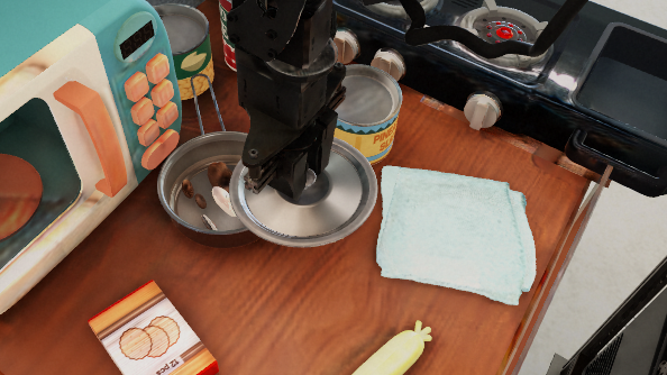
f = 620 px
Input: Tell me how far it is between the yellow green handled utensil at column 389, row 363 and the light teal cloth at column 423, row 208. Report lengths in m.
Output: 0.139
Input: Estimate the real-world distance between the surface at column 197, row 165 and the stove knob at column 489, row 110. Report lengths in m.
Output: 0.249
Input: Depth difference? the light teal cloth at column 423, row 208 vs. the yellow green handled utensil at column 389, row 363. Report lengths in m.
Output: 0.096
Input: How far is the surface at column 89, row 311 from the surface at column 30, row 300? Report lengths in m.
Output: 0.041
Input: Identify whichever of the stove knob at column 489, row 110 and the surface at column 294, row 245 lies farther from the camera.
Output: stove knob at column 489, row 110
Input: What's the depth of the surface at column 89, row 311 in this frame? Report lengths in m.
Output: 0.416
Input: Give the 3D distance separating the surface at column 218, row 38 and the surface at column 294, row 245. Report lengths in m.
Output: 0.291
